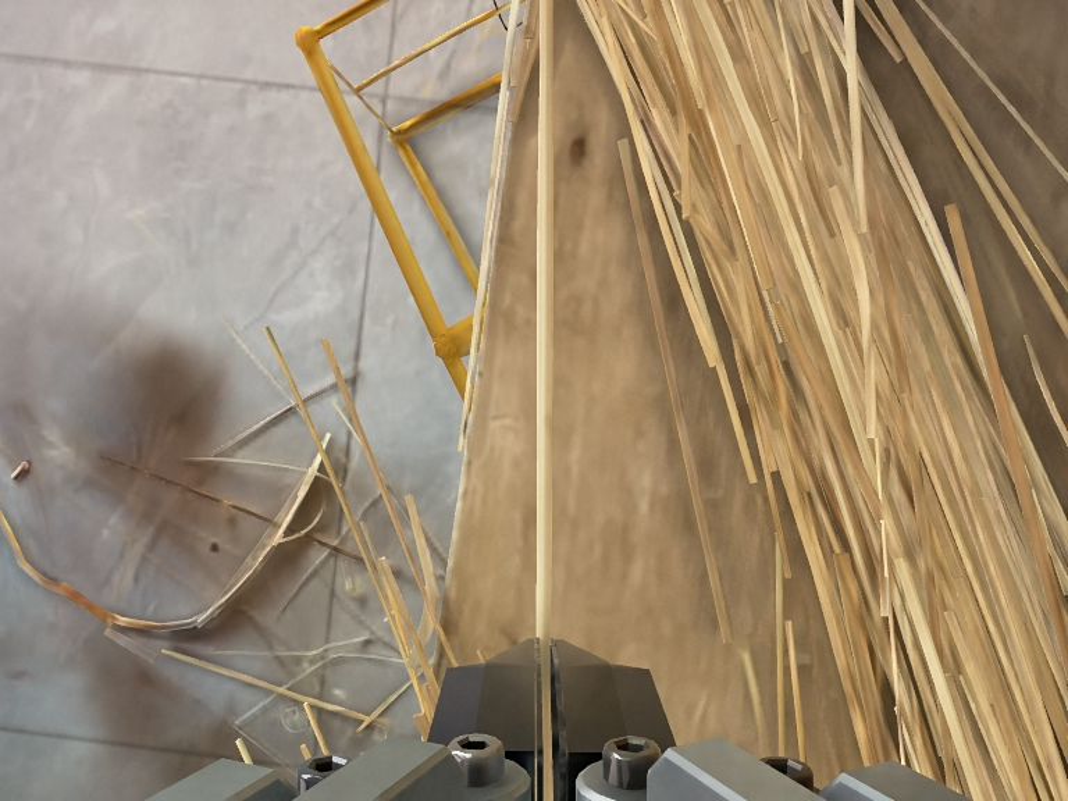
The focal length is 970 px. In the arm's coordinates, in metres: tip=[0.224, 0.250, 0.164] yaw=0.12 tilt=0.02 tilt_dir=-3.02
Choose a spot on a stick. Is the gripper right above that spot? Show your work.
Stick: at (362, 545)
Where the gripper would land: (547, 509)
Offset right in the image: about -0.057 m
Offset up in the image: about -0.011 m
Image right, in the arm's axes = (cos(yaw), sin(yaw)) = (cos(0.12), sin(0.12)) = (0.993, 0.120)
Image up, in the arm's axes = (-sin(yaw), cos(yaw)) = (-0.120, 0.993)
Move = offset right * image right + offset up * image up = -0.057 * (0.993, 0.120) + (-0.011) * (-0.120, 0.993) = (-0.055, -0.018) m
New position = tip + move = (0.224, 0.250) + (-0.055, -0.018) = (0.169, 0.232) m
Distance to move = sqrt((-0.055)^2 + (-0.018)^2) = 0.058 m
Lined up (within 0.02 m)? 0.058 >= 0.02, so no
